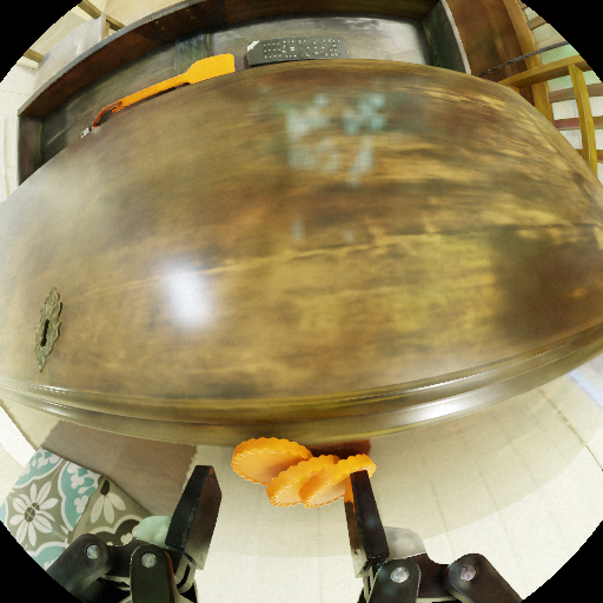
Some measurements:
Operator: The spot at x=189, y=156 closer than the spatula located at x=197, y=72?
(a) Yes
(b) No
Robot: (a)
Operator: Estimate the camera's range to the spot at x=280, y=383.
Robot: 3 in
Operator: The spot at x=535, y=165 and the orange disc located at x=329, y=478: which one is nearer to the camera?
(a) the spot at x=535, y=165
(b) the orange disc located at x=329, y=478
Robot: (b)
